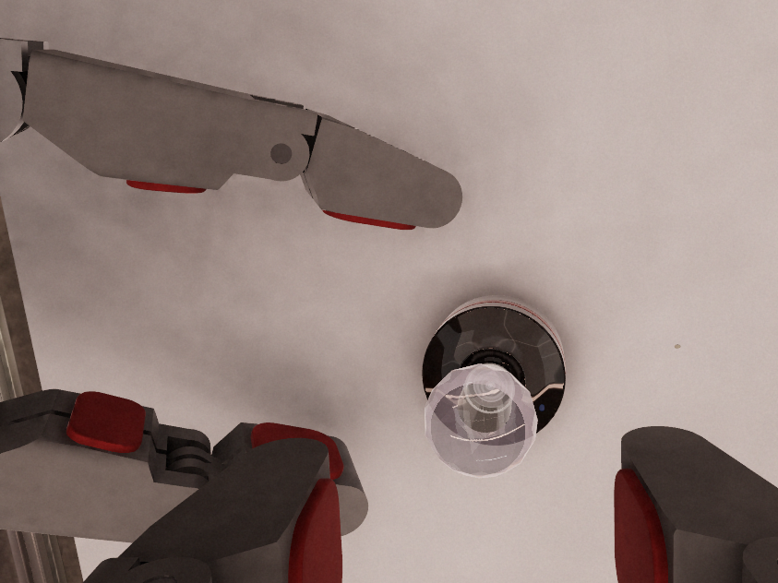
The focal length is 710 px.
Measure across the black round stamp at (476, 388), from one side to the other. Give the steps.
Real size: about 5.2 cm
Edge pixels: (423, 388), (564, 388)
Apparent size = 564 - 423 = 141 px
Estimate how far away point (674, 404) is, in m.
0.276
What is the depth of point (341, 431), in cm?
29.4
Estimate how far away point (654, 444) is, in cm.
15.9
